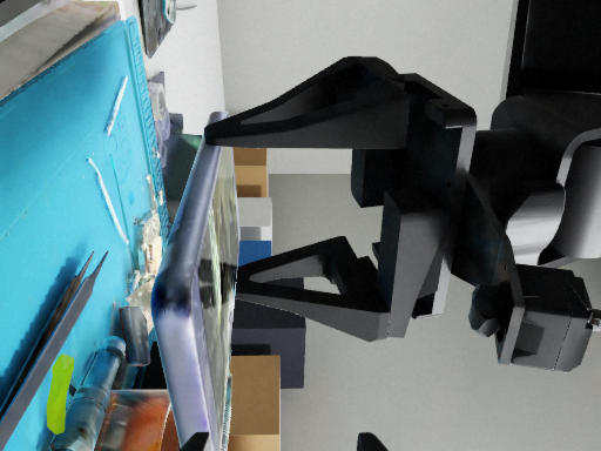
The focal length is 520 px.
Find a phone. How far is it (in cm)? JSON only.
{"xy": [197, 234], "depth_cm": 14.7}
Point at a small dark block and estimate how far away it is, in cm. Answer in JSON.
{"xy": [142, 354], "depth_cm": 31.0}
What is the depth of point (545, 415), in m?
0.814
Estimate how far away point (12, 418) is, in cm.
18.2
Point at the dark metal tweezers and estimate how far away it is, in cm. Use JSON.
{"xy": [9, 419], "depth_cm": 18.1}
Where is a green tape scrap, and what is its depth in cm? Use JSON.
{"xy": [65, 361], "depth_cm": 22.8}
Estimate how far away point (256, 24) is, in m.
1.106
